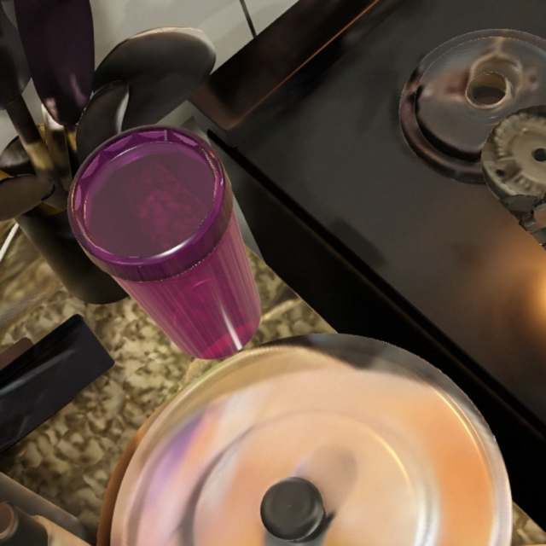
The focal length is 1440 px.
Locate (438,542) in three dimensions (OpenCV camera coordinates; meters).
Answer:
(0.101, 0.164, 0.878)

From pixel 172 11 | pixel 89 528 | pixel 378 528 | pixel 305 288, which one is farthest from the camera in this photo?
pixel 305 288

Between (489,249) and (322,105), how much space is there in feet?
0.619

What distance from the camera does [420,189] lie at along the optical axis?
1.089m

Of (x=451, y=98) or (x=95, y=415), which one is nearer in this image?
(x=95, y=415)

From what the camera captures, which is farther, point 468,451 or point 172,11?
point 172,11

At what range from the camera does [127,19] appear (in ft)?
3.427

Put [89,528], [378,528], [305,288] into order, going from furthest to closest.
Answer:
[305,288], [89,528], [378,528]

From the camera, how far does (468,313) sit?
1033mm

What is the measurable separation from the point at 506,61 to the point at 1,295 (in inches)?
16.85

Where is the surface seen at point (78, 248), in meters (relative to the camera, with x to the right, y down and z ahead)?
(-0.135, -0.017, 0.998)

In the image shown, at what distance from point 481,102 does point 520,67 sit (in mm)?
40

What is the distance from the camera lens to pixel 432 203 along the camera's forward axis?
1081mm

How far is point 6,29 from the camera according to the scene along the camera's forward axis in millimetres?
941

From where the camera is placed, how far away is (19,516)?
0.755 m

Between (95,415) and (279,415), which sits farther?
(95,415)

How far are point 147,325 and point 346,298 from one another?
189 mm

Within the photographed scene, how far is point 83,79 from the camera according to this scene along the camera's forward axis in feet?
3.116

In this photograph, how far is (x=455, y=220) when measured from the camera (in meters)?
1.070

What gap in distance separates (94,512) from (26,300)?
0.183 m

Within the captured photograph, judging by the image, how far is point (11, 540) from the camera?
75.3cm

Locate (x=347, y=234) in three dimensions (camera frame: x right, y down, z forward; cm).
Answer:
(5.6, -2.9, 108.4)

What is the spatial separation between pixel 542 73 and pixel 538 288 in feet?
0.583
